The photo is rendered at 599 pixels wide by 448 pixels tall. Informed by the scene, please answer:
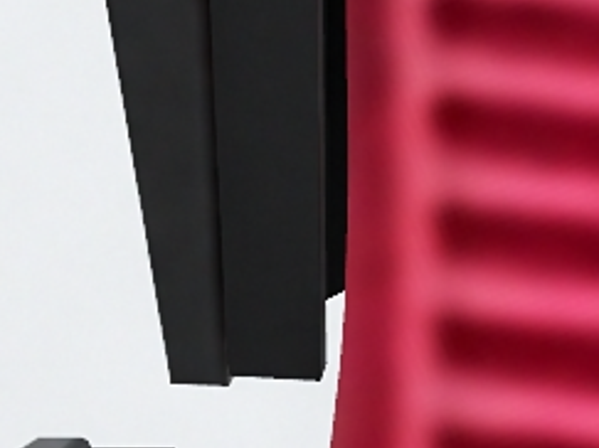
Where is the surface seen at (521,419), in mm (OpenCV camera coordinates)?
(17, 15, 99)

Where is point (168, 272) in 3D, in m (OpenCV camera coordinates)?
(-0.010, 0.004, 0.102)

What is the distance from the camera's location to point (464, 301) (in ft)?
0.330

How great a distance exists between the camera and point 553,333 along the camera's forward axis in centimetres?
9.9

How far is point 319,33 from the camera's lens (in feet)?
0.312

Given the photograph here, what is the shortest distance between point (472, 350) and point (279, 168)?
2.0cm

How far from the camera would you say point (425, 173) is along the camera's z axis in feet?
0.336

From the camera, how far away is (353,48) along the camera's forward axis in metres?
0.105

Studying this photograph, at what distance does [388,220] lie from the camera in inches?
4.03

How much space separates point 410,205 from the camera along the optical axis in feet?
0.335

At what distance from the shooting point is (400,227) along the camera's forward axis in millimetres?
102

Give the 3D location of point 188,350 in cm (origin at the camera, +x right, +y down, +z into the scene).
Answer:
(-0.9, 1.0, 10.5)

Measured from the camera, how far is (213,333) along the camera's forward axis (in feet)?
0.341
